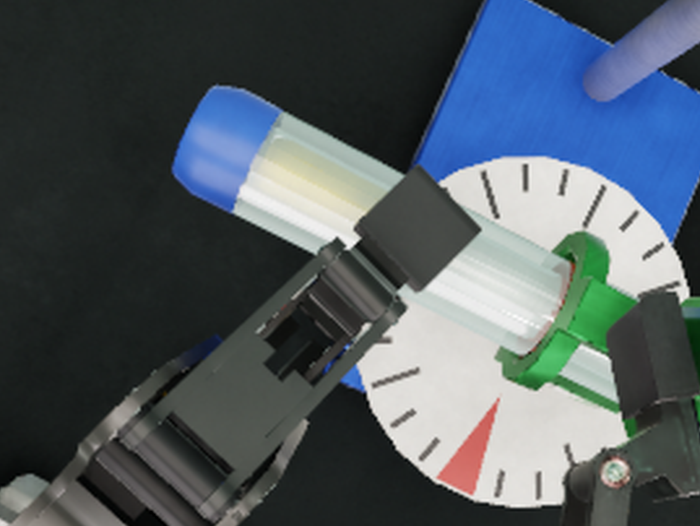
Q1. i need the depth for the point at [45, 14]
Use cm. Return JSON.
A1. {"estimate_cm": 33.3}

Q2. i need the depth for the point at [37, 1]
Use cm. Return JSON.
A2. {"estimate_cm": 33.3}

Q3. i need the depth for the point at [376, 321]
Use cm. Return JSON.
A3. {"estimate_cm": 14.6}

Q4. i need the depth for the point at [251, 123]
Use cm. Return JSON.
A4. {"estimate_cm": 17.0}

